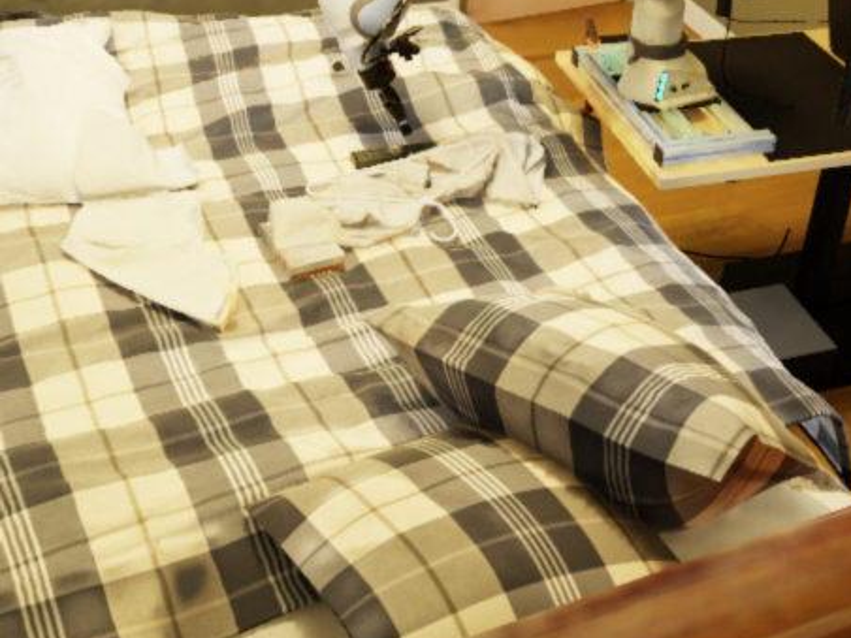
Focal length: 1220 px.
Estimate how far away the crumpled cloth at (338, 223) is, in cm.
233.4
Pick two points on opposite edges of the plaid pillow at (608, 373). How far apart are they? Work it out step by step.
Physical size ≈ 27.0 cm
Opposite edges: (557, 464), (641, 316)
Size in pixels = √((641 - 557)² + (464 - 316)²) = 170 px
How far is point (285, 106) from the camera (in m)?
2.754
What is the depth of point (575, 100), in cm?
430.8
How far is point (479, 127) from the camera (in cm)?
279.9
